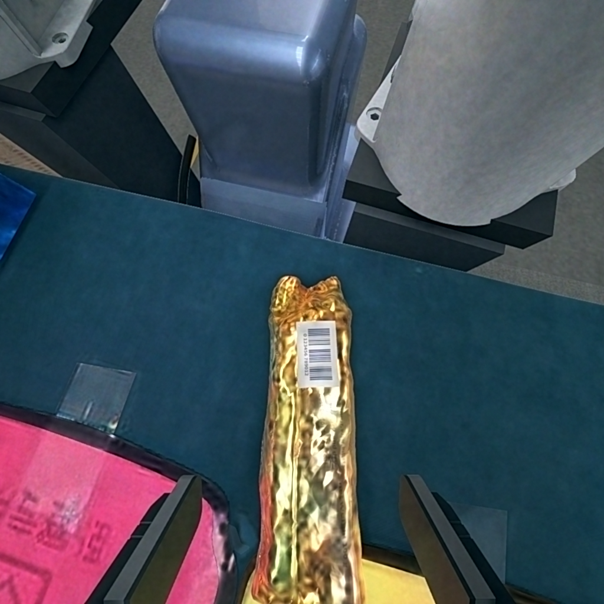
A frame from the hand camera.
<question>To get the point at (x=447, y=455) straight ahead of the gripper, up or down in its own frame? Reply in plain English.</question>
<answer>To aim directly at the point at (x=447, y=455), the end effector must shift, in its own frame, down.</answer>
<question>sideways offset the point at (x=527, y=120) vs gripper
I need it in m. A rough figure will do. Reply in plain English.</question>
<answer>The TCP must translate sideways to align with the point at (x=527, y=120), by 0.12 meters to the right.</answer>
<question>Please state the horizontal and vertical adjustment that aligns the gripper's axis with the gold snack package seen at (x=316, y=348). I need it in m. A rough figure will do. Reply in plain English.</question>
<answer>In the gripper frame, pointing the fingers straight at the gold snack package seen at (x=316, y=348) calls for a shift of 0.01 meters to the right and 0.05 meters up.</answer>
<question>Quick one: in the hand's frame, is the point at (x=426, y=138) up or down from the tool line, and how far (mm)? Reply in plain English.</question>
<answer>For the arm to point straight at the point at (x=426, y=138), its up/down shift in the gripper frame is 188 millimeters up.</answer>
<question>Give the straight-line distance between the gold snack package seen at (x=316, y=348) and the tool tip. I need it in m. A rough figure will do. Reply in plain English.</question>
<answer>The gap from the gripper tips to the gold snack package seen at (x=316, y=348) is around 0.06 meters.</answer>
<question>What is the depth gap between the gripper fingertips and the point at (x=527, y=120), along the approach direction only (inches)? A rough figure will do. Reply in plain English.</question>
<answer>In the gripper's forward direction, the gap from the tips to the point at (x=527, y=120) measures 1 inch.</answer>
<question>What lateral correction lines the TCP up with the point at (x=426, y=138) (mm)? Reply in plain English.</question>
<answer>Compared with the fingertips, the point at (x=426, y=138) sits off to the side by 85 millimeters to the right.</answer>
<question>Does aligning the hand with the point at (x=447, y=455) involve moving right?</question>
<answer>Yep</answer>
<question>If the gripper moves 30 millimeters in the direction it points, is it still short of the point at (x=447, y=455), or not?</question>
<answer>Yep</answer>
